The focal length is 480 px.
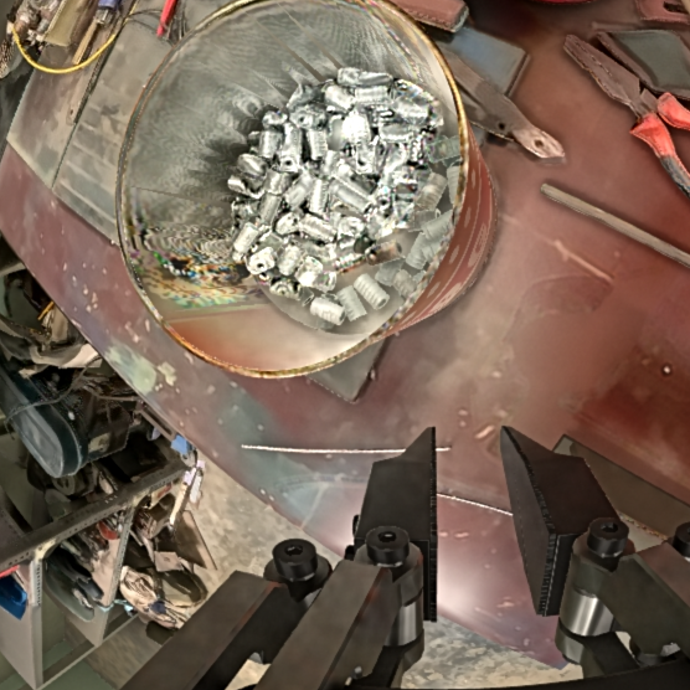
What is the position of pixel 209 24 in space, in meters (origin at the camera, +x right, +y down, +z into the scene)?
(-0.062, -0.126, 0.160)

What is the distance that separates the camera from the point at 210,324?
8.10 inches

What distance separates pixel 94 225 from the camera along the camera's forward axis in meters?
0.41

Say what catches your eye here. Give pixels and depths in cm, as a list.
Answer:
- red brown tin can (216, 118): 22.0 cm

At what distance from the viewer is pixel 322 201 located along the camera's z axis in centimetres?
23.5

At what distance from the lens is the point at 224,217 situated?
0.26 m

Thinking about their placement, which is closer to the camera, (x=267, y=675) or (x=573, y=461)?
(x=267, y=675)

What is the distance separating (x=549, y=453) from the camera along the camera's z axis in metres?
0.10

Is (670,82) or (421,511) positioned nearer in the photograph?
(421,511)

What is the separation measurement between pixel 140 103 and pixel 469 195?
0.14 metres

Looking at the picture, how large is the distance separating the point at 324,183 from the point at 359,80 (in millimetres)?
57

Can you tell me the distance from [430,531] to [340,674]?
0.115 ft

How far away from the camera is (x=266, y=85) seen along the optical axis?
22.2 cm

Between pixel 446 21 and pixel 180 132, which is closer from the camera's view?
pixel 180 132

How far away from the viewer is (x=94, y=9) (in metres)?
0.38

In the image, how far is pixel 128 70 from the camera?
37.4cm

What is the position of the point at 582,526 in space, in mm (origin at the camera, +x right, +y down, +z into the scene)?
(37, 31, 68)

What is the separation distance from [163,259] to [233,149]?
0.274 ft
